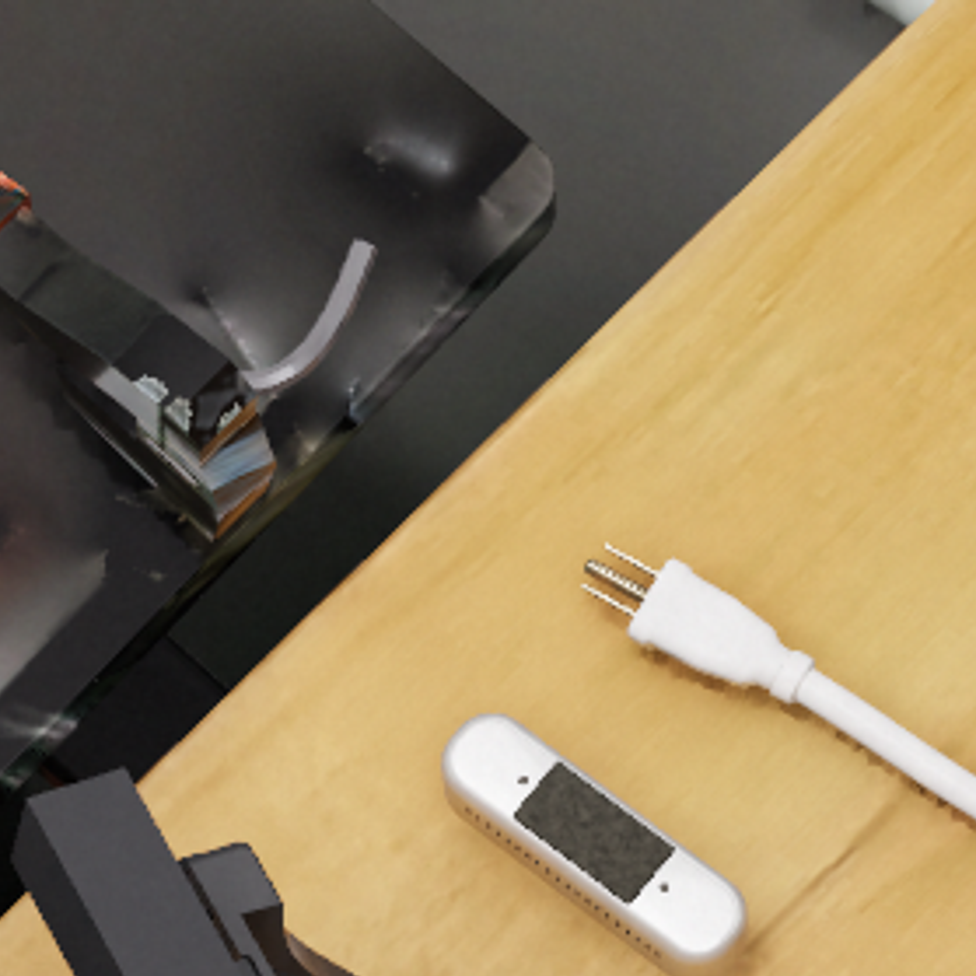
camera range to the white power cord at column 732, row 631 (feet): 5
